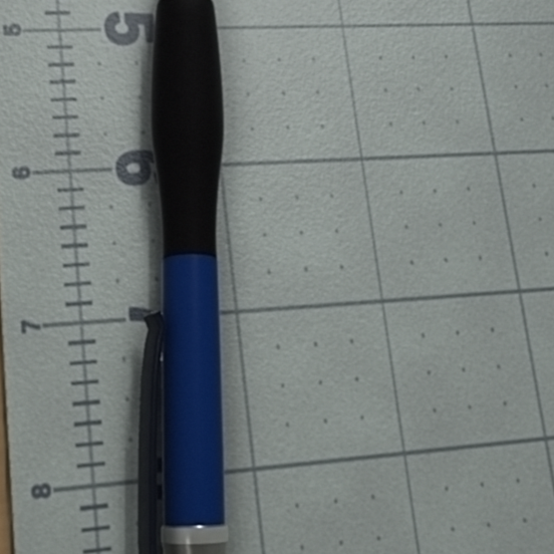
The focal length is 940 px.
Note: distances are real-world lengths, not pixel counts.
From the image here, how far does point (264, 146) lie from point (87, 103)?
31 millimetres

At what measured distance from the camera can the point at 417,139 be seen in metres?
0.170

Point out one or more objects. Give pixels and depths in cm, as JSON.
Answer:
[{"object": "pen", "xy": [185, 235], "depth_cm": 14.6}]

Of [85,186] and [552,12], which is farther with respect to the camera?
[552,12]

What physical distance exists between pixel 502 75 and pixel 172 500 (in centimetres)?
9.8

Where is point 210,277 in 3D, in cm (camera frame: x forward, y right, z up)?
(14.6, -1.0, 0.0)

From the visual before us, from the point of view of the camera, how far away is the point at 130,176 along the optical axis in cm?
15.6

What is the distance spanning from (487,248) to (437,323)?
0.017 metres

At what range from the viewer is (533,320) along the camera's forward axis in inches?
6.63

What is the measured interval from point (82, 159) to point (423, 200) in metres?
0.060

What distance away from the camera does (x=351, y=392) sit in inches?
6.19

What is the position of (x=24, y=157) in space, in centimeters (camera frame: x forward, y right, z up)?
(15.2, -4.1, 2.0)

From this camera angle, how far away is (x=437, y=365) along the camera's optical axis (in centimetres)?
16.2

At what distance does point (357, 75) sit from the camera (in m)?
0.170

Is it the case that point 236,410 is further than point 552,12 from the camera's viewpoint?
No

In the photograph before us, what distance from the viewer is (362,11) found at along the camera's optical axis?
0.173 m

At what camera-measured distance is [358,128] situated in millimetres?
168
